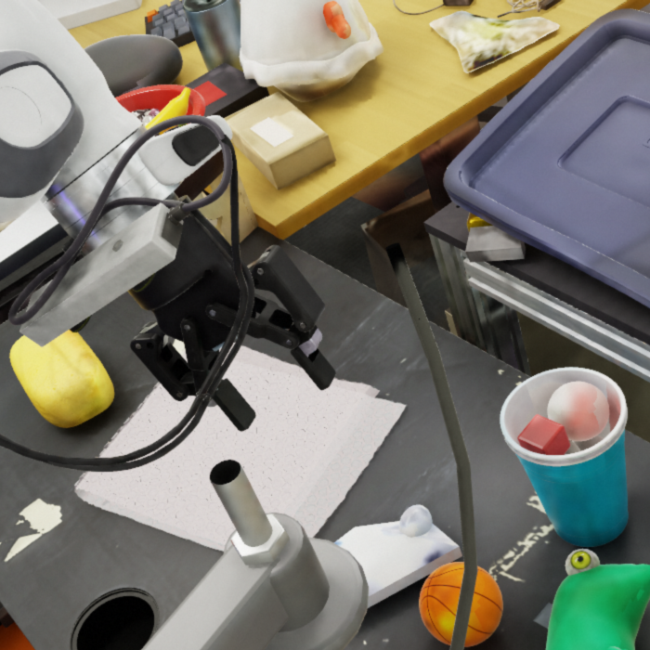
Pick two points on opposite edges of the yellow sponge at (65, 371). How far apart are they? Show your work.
Physical size ≈ 8.2 cm
Edges: (26, 395), (94, 354)
Size in pixels = √((94 − 26)² + (395 − 354)²) = 79 px
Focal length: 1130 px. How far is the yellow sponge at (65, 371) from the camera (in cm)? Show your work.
Depth = focal length × physical size ÷ size in pixels = 1130 × 8.2 ÷ 79 = 117.3 cm
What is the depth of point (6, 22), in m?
0.710
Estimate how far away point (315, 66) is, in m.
1.446
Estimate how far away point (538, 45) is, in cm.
146.2
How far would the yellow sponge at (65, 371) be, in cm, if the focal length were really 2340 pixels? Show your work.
Depth = focal length × physical size ÷ size in pixels = 2340 × 8.2 ÷ 79 = 242.9 cm
